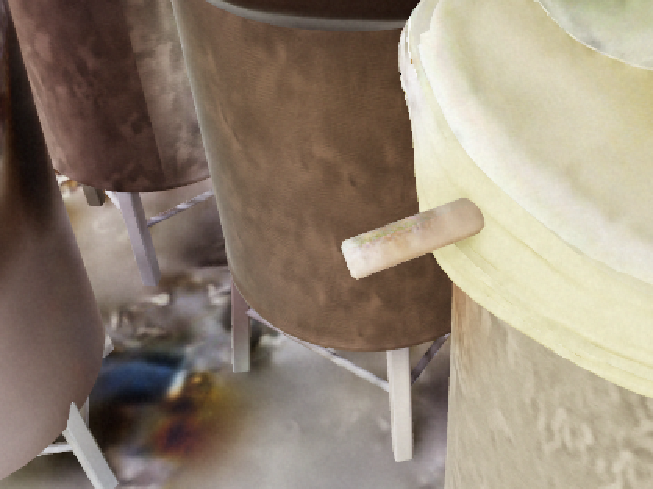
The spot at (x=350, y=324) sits 1107 mm from the camera.
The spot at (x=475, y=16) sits 555 mm from the camera.
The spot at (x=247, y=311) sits 1331 mm from the camera.
